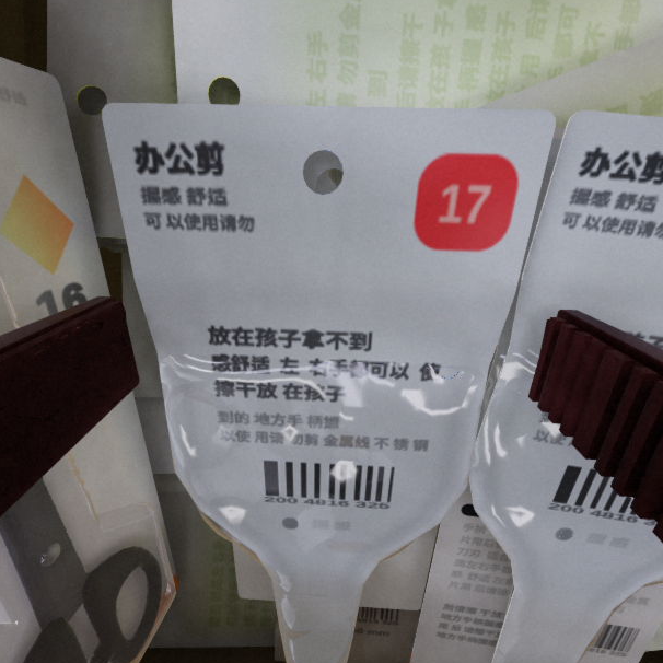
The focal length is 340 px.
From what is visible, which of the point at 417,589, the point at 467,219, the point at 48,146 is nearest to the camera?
the point at 467,219

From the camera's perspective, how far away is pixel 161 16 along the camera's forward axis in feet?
0.337

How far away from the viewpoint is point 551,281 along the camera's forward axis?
0.259 ft

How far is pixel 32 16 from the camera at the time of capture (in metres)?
0.110

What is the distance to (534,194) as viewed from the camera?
0.213 ft

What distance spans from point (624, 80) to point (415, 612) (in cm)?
21.5

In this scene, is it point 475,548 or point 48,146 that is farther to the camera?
point 475,548

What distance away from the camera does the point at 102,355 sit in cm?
6.8

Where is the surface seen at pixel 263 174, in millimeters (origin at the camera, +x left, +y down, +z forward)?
(13, -31, 66)

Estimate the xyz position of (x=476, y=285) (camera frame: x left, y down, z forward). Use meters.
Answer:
(-0.031, -0.010, 0.072)

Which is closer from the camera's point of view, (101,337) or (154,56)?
(101,337)

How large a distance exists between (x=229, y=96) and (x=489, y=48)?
0.257 ft

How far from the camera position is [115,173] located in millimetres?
67

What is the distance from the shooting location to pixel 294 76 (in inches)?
3.71

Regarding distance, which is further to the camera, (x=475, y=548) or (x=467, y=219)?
(x=475, y=548)

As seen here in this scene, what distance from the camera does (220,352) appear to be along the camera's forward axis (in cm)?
8.1

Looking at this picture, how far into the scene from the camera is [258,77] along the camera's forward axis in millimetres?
94

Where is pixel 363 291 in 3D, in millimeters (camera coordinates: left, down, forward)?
(-7, -9, 74)

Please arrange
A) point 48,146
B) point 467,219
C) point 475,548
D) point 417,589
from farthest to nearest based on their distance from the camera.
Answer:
point 417,589 > point 475,548 > point 48,146 > point 467,219

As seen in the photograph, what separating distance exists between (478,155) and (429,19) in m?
0.061

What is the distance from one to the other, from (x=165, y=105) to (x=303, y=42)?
5.4 cm

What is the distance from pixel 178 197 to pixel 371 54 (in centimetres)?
7.1

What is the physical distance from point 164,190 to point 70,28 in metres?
0.085
